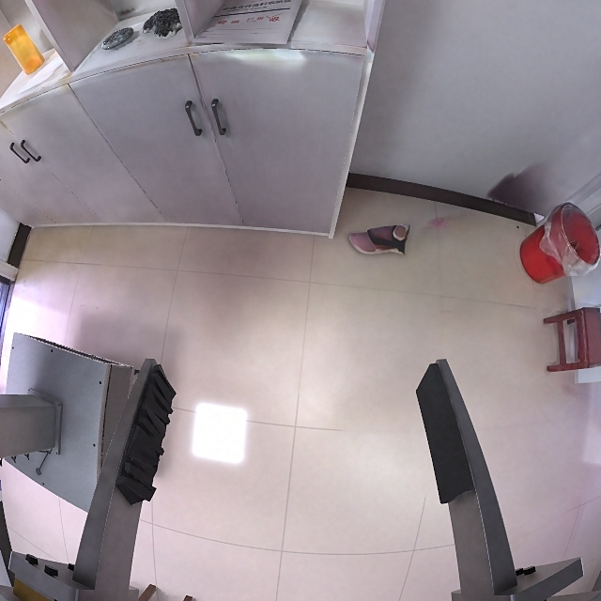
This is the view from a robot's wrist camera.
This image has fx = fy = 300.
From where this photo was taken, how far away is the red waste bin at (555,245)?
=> From the viewpoint of this photo, the red waste bin at (555,245) is 99.9 centimeters away.
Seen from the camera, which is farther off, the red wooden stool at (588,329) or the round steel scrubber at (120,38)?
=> Between the red wooden stool at (588,329) and the round steel scrubber at (120,38), the one lying at greater depth is the red wooden stool.
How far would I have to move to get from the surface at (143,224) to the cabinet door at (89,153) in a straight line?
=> In the real scene, the surface at (143,224) and the cabinet door at (89,153) are separated by 59.5 centimeters, point to point.
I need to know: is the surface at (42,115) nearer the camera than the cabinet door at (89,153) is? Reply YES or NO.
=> YES
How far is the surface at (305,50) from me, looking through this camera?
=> The camera is separated from the surface at (305,50) by 44.6 centimeters.
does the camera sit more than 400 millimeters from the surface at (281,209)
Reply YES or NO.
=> YES
